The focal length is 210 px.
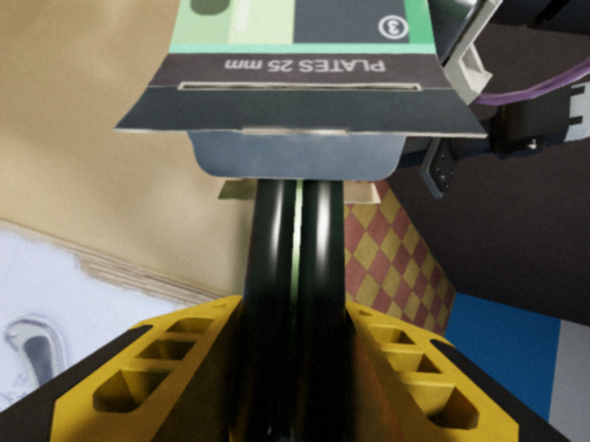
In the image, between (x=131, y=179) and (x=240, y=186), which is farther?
(x=131, y=179)

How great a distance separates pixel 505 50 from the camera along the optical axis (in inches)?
36.52

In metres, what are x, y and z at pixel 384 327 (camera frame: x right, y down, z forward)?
(0.028, 0.034, 0.068)

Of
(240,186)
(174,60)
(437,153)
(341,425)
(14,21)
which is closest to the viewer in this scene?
(341,425)

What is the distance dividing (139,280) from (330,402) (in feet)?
1.090

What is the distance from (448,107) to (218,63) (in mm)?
98

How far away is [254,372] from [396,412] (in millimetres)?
42

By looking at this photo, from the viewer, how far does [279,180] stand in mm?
84

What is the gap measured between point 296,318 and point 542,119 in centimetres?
44.4

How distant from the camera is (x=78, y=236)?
0.273 metres

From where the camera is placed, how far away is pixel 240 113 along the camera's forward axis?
78 mm

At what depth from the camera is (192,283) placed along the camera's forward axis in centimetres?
34.8

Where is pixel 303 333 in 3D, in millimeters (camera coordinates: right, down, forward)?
(3, 36, 68)

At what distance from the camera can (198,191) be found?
34.9 centimetres

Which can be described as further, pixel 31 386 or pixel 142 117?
pixel 31 386

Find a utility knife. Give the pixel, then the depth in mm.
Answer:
(27, 341), 246 mm

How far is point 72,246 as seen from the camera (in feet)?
0.885

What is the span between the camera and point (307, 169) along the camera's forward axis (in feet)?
0.263
